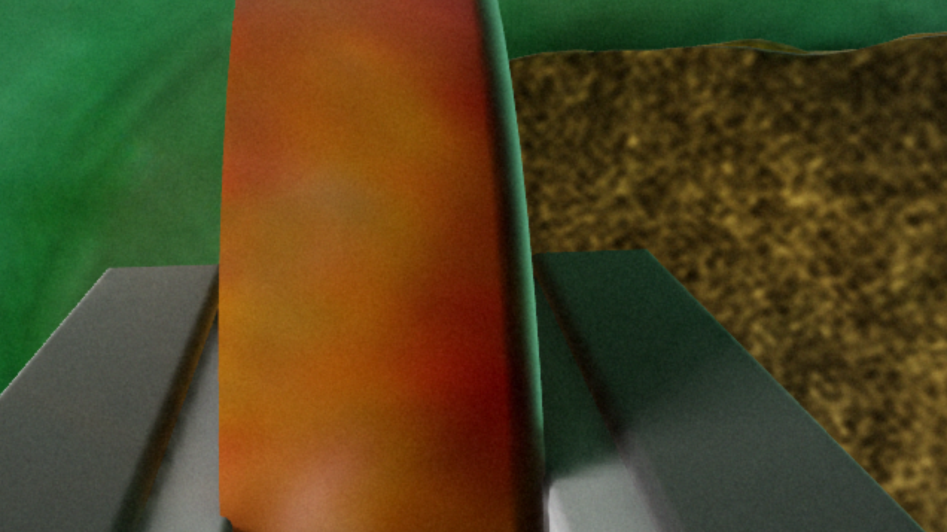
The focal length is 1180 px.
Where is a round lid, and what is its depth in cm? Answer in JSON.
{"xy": [393, 121], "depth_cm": 4.4}
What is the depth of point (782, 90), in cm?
16.5
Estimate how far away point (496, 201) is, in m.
0.043
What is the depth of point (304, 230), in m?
0.042
